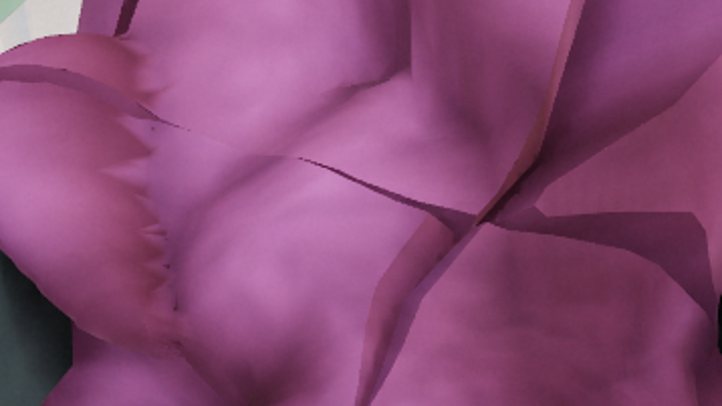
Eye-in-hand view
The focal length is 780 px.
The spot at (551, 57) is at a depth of 0.063 m.
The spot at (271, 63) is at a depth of 0.072 m.
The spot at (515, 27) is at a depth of 0.063 m.
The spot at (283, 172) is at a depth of 0.070 m.
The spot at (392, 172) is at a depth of 0.070 m.
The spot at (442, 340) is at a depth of 0.065 m.
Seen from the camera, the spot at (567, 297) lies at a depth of 0.062 m.
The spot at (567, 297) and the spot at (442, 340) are 0.011 m apart.
